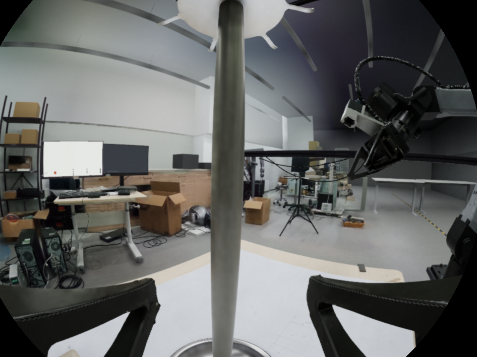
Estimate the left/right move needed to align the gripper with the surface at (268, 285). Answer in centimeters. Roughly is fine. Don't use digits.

Nine centimetres right

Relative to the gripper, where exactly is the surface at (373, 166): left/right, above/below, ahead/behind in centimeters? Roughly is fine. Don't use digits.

Twenty-three centimetres right, six centimetres up, fifteen centimetres forward

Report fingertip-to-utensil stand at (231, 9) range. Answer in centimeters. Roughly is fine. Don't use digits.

Seventeen centimetres

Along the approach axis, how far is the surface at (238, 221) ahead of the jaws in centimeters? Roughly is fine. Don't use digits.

Four centimetres

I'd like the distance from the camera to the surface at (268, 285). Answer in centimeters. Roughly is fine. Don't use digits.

Thirty-three centimetres

